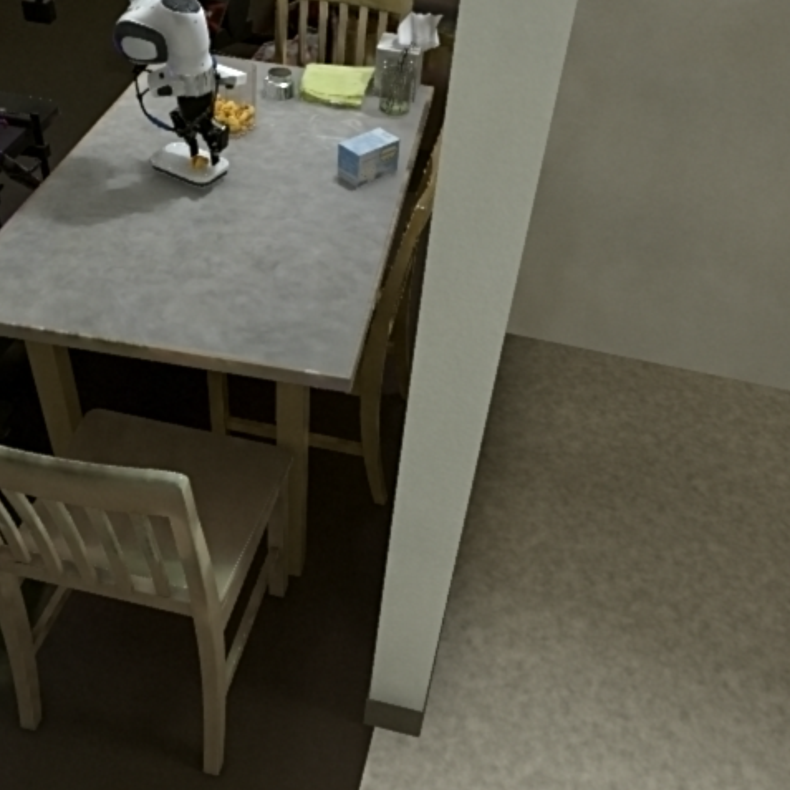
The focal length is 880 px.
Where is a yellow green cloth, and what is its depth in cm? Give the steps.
Position in the image: (330, 86)
Endpoints: (301, 82), (365, 87)
Size in pixels = √((365 - 301)² + (87 - 82)²) = 64 px
Real size ≈ 16.6 cm
Distance from the camera = focal length · real size / size in pixels = 880 · 16.6 / 64 = 228.3 cm
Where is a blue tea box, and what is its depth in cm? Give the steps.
Position in the image: (371, 164)
Endpoints: (337, 169), (398, 145)
Size in pixels = √((398 - 337)² + (169 - 145)²) = 66 px
Real size ≈ 14.9 cm
Distance from the camera = focal length · real size / size in pixels = 880 · 14.9 / 66 = 198.7 cm
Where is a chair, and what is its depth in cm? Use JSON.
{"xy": [141, 535], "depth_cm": 128.0}
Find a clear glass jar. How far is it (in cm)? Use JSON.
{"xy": [391, 106], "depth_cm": 220.8}
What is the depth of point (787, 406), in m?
2.692
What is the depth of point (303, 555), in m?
2.083
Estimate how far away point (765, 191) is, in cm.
234.8
